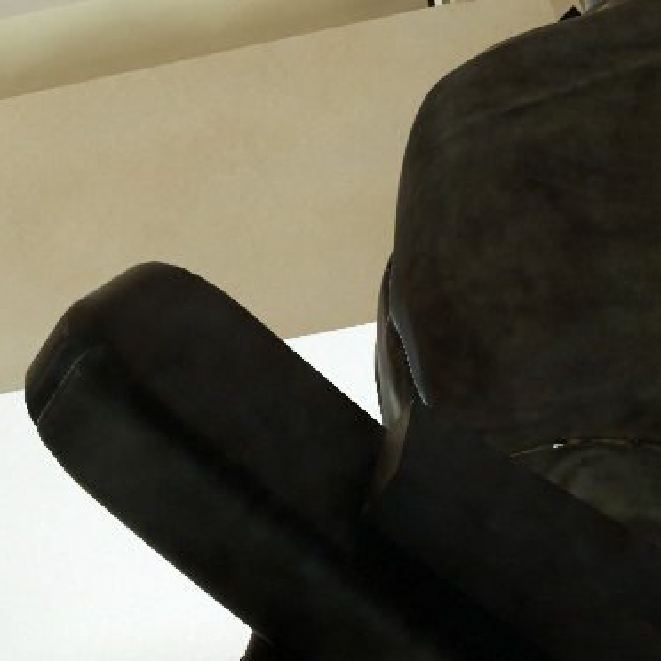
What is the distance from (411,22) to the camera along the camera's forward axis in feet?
4.469

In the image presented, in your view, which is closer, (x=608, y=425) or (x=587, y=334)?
(x=608, y=425)

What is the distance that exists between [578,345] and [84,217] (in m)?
0.817

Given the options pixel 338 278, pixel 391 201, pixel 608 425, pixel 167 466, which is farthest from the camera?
pixel 391 201

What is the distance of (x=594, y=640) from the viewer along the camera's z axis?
0.435 ft

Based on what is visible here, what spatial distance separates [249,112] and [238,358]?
3.826 ft

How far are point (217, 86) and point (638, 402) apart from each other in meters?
0.983

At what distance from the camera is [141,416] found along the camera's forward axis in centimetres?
12.4

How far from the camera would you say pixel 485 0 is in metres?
1.360

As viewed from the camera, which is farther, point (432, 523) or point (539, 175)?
point (539, 175)

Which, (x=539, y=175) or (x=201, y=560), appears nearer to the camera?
(x=201, y=560)

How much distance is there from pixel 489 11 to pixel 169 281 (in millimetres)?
1248

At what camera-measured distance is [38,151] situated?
1.334 metres

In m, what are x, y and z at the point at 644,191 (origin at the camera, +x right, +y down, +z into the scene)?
(0.127, -0.057, 0.482)

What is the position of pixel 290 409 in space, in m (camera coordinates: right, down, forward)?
(-0.005, 0.010, 0.150)

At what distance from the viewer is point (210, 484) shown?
4.88 inches

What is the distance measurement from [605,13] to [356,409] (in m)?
0.404

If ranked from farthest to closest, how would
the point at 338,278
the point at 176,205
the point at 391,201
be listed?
1. the point at 176,205
2. the point at 391,201
3. the point at 338,278

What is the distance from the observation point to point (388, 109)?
4.040 ft

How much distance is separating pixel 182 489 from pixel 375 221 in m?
0.973

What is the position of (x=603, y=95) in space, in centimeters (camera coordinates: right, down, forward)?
(11.4, -9.8, 50.1)

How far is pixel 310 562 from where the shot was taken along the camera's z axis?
0.125m

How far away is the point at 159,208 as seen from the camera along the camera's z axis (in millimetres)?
1190
